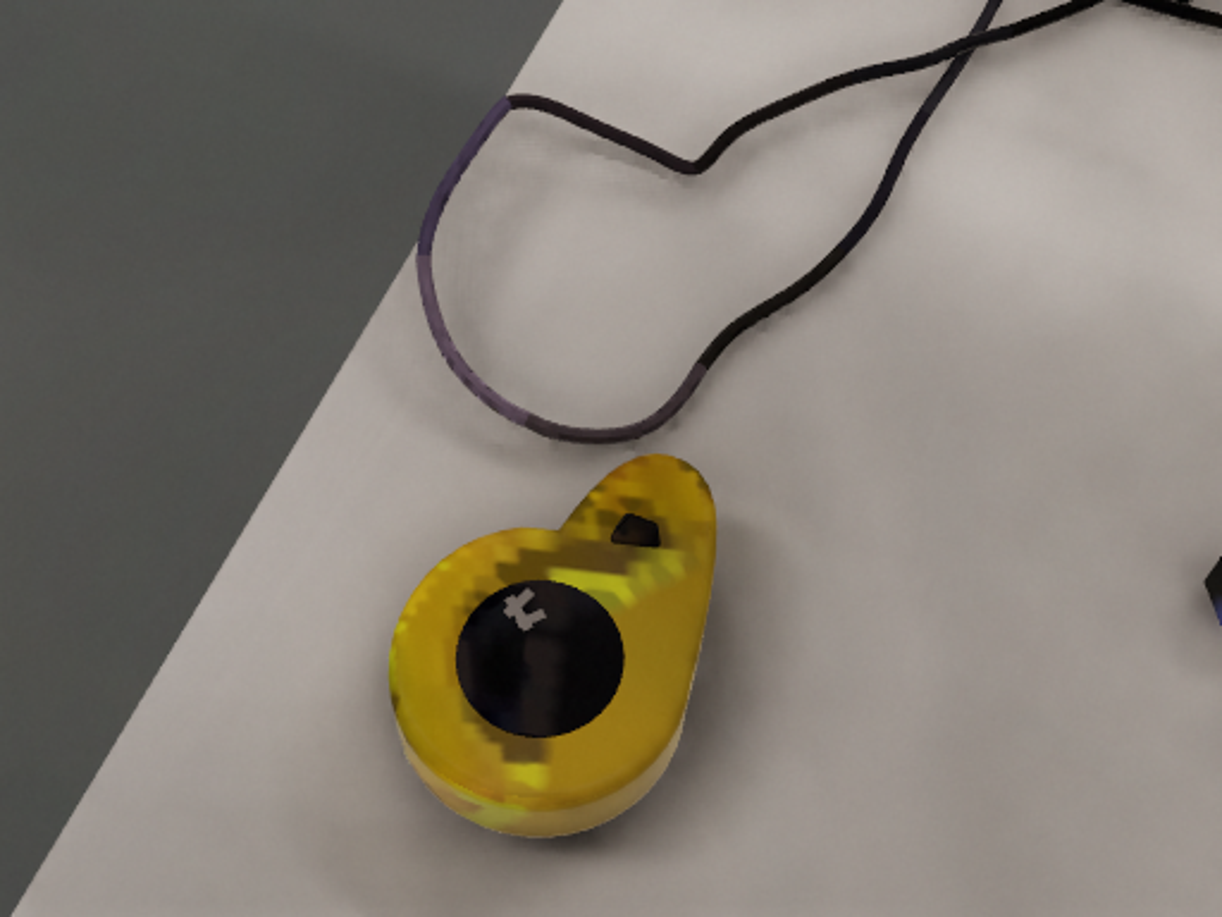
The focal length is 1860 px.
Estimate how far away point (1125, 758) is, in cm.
29.7
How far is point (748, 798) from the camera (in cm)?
29.2
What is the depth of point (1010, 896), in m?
0.286
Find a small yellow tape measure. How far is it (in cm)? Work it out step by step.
Position in the image: (526, 729)
Opposite edges: (403, 751), (710, 592)
Apparent size = sqrt((710 - 403)^2 + (751 - 592)^2) = 346 px
Real size ≈ 5.3 cm
Depth = focal length * real size / apparent size = 1860 * 5.3 / 346 = 28.5 cm
